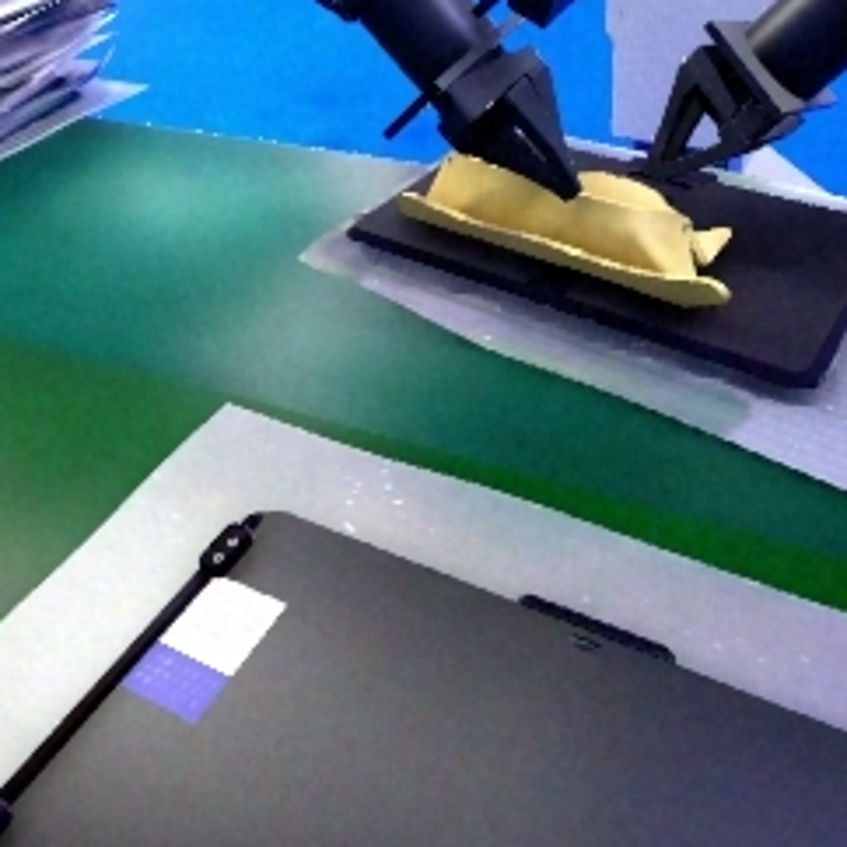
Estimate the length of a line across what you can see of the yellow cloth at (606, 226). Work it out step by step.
True size ≈ 19.8 cm
Edges: (439, 171), (710, 260)
Apparent size = sqrt((710 - 439)^2 + (260 - 171)^2) = 285 px
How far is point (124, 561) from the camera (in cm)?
39.8
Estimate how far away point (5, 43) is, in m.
0.78
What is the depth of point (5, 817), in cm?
29.7
